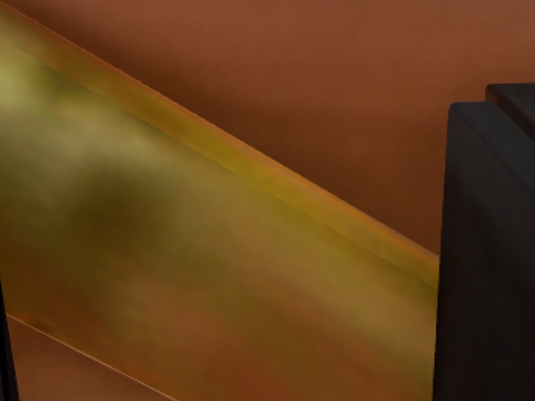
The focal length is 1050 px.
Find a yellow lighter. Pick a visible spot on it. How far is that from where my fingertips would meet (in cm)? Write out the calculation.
Where the fingertips would meet: at (222, 276), depth: about 8.1 cm
Yellow lighter: at (223, 316), depth: about 8.2 cm
Ahead = object depth - fingertip depth = 8.2 - 8.1 = 0.1 cm
Right of the fingertips: about 0.0 cm
Down from the fingertips: about 0.3 cm
Total distance = sqrt(ahead^2 + right^2 + down^2) = sqrt(0.1^2 + 0.0^2 + 0.3^2) = 0.3 cm
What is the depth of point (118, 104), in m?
0.08
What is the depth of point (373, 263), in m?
0.08
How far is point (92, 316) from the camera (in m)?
0.08
